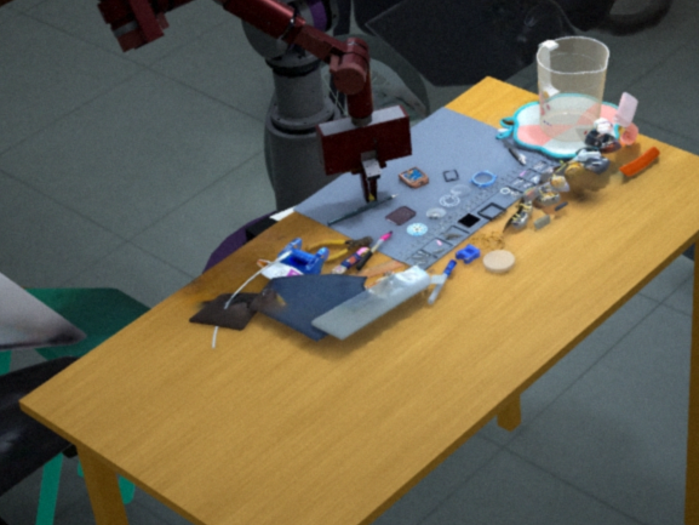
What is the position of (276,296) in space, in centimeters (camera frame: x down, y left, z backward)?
(5.7, 12.2, -281.3)

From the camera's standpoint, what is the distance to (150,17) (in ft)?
10.033

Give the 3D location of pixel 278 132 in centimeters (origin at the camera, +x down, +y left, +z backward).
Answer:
(-27.2, 15.0, -351.4)

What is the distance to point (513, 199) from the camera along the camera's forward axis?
3.008 metres

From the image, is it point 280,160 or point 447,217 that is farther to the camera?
point 280,160

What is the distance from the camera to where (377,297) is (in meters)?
2.769

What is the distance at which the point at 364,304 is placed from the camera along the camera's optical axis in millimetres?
2757

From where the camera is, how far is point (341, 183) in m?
3.099

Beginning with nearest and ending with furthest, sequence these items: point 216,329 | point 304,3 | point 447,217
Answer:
point 216,329, point 447,217, point 304,3

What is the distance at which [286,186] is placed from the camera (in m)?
3.582

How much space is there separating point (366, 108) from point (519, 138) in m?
0.374

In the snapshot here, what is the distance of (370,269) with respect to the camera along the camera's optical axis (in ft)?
9.464

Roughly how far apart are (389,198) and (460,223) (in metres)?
0.153

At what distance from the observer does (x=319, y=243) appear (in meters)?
2.946

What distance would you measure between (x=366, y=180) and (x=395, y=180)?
0.321 feet

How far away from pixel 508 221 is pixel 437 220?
13.2 centimetres

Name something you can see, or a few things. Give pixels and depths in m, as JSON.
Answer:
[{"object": "grey work mat", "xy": [440, 150], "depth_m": 3.154}, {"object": "yellow handled pliers", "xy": [359, 243], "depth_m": 2.932}, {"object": "clear plastic pitcher", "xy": [574, 63], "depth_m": 3.143}, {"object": "dark cloth", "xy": [315, 298], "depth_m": 2.795}, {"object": "dark pouch", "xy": [239, 320], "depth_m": 2.799}]

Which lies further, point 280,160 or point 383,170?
point 280,160
